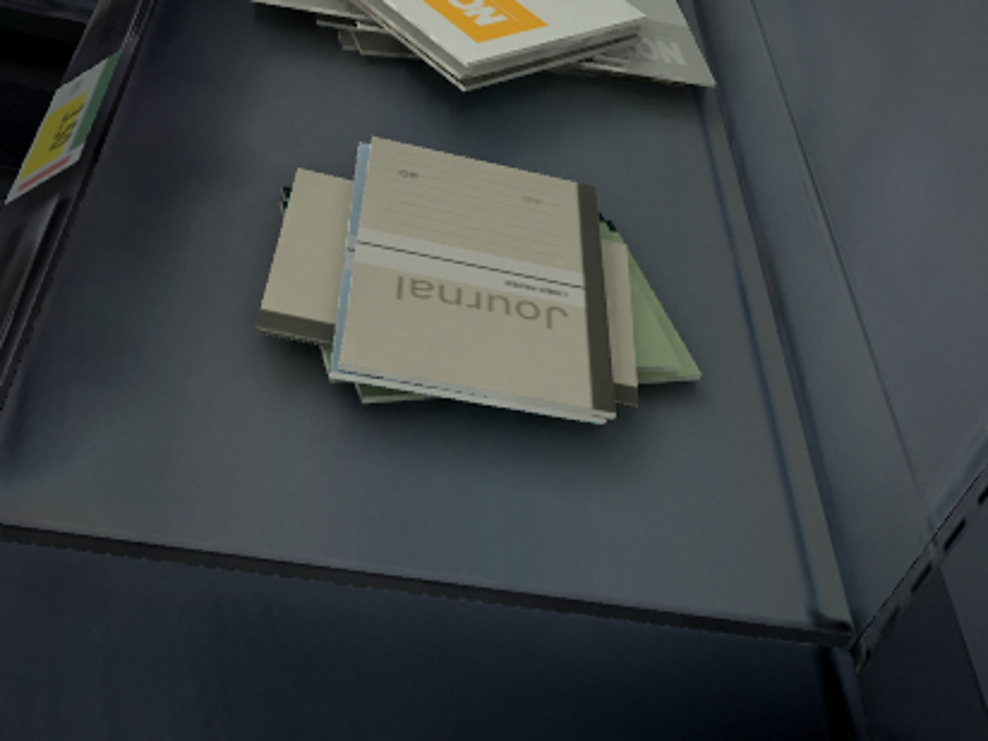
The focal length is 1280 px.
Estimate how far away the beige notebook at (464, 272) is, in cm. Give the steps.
Physical size: about 10.2 cm
Endpoints: (355, 253), (606, 299)
Size in pixels = sqrt((606 - 355)^2 + (299 - 253)^2) = 255 px
Distance = focal length * physical size / size in pixels = 1280 * 10.2 / 255 = 51.2 cm
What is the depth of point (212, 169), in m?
0.551
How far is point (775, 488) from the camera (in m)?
0.515
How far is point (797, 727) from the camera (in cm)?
43.1
